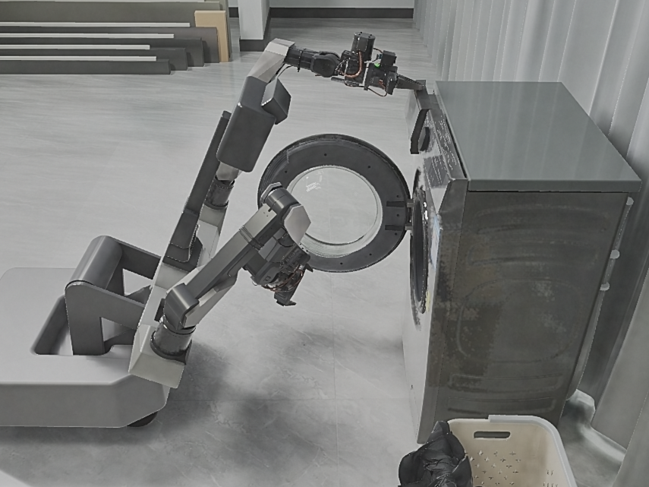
Distance of the point at (139, 416) from the lens?
(A) 1.78 m
(B) 3.58 m
(C) 14.43 m
(D) 7.19 m
(A) 1.78 m
Depth of the point at (518, 418) from the viewer?
(A) 2.07 m
(B) 1.45 m
(B) 1.45 m
How long would a straight line from the point at (139, 416) to the point at (631, 224) be?
(A) 10.61 m
(B) 2.74 m
(C) 1.39 m
(D) 5.39 m
(C) 1.39 m
Tell me how far it is between the point at (503, 131) and the point at (518, 418).
(A) 0.66 m
(B) 0.40 m
(A) 0.66 m
I'm trying to tell which is farther from the camera, the point at (26, 273) or the point at (503, 131).
(A) the point at (26, 273)
(B) the point at (503, 131)
(A) the point at (26, 273)
From the point at (26, 273), how far is the point at (640, 405)?
(A) 3.36 m
(B) 1.84 m
(B) 1.84 m
